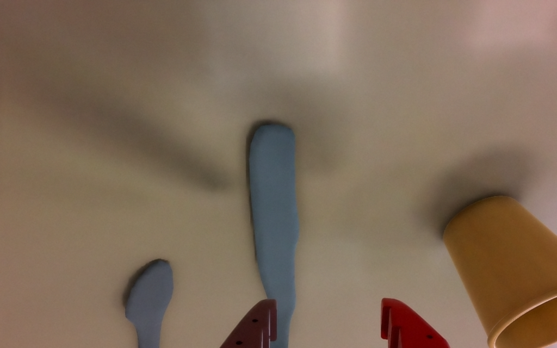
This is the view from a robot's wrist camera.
spatial distance the grey utensil @ [271, 150] to the spot at [422, 134] = 55 millimeters
lens-to-grey utensil @ [271, 150] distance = 133 millimeters
the spot at [317, 331] / the spot at [256, 1] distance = 182 millimeters
distance from camera to the spot at [140, 118] = 120 millimeters
the spot at [43, 199] z distance from camera = 131 millimeters
the spot at [43, 199] distance from the spot at [140, 118] = 43 millimeters
